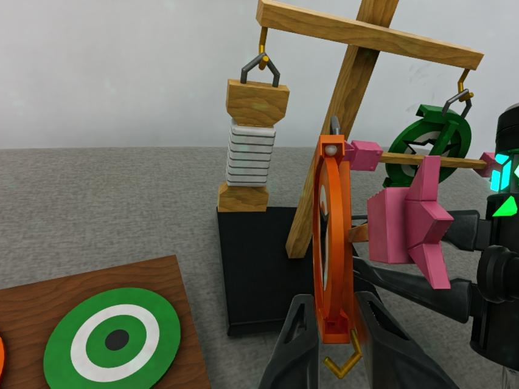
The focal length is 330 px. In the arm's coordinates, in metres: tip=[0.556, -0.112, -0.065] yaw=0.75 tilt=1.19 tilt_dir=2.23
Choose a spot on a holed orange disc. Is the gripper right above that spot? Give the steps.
Holed orange disc: at (331, 225)
Where the gripper would land: (324, 325)
Offset right in the picture ≈ -0.006 m, after correcting for the viewing angle (in raw pixels, the point is right of the landing spot)
Offset up in the picture ≈ 0.014 m
Picture right, in the arm's axes = (cos(yaw), sin(yaw)) = (cos(0.75), sin(0.75)) = (0.732, 0.682)
Picture up, in the arm's axes = (-sin(yaw), cos(yaw)) = (-0.682, 0.732)
Move = offset right · picture right + offset up · picture up = -0.006 · (0.732, 0.682) + 0.014 · (-0.682, 0.732) = (-0.014, 0.006) m
Goal = tip + move = (0.556, -0.112) + (-0.014, 0.006) = (0.542, -0.106) m
Distance to move = √((-0.014)² + 0.006²) = 0.015 m
Lined up (within 0.02 m)? 0.015 < 0.02, so yes
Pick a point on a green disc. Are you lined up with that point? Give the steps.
Green disc: at (97, 354)
Where the gripper would land: (324, 325)
Offset right in the picture ≈ -0.086 m
Offset up in the picture ≈ 0.017 m, after correcting for the viewing angle (in raw pixels, the point is below the landing spot)
Picture right, in the arm's axes = (cos(yaw), sin(yaw)) = (cos(0.75), sin(0.75)) = (0.732, 0.682)
Picture up, in the arm's axes = (-sin(yaw), cos(yaw)) = (-0.682, 0.732)
Move = offset right · picture right + offset up · picture up = -0.086 · (0.732, 0.682) + 0.017 · (-0.682, 0.732) = (-0.075, -0.046) m
Goal = tip + move = (0.556, -0.112) + (-0.075, -0.046) = (0.481, -0.158) m
Distance to move = √((-0.075)² + (-0.046)²) = 0.088 m
Lined up (within 0.02 m)? 0.088 ≥ 0.02, so no
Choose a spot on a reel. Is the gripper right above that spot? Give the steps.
Reel: at (271, 103)
Where the gripper would land: (324, 325)
Offset right in the picture ≈ -0.028 m
Offset up in the picture ≈ 0.102 m
Picture right, in the arm's axes = (cos(yaw), sin(yaw)) = (cos(0.75), sin(0.75)) = (0.732, 0.682)
Picture up, in the arm's axes = (-sin(yaw), cos(yaw)) = (-0.682, 0.732)
Move = offset right · picture right + offset up · picture up = -0.028 · (0.732, 0.682) + 0.102 · (-0.682, 0.732) = (-0.090, 0.056) m
Goal = tip + move = (0.556, -0.112) + (-0.090, 0.056) = (0.466, -0.056) m
Distance to move = √((-0.090)² + 0.056²) = 0.106 m
Lined up (within 0.02 m)? 0.106 ≥ 0.02, so no
